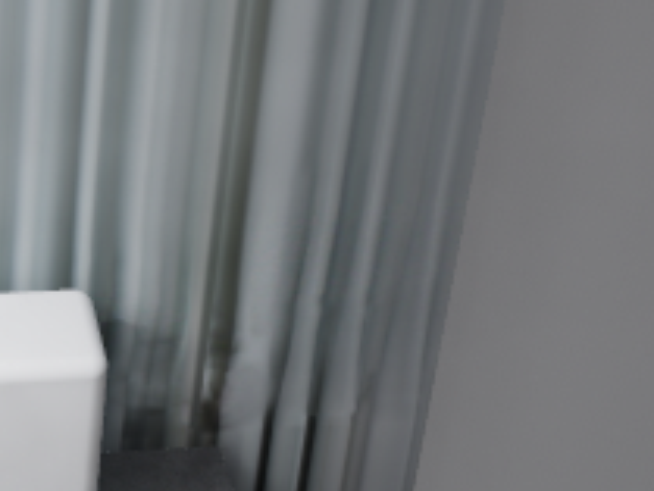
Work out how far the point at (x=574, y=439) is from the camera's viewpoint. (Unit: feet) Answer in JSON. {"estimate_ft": 17}
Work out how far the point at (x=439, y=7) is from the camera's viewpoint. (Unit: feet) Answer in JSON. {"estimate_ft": 14}
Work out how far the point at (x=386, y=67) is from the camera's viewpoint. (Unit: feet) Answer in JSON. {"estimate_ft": 14}
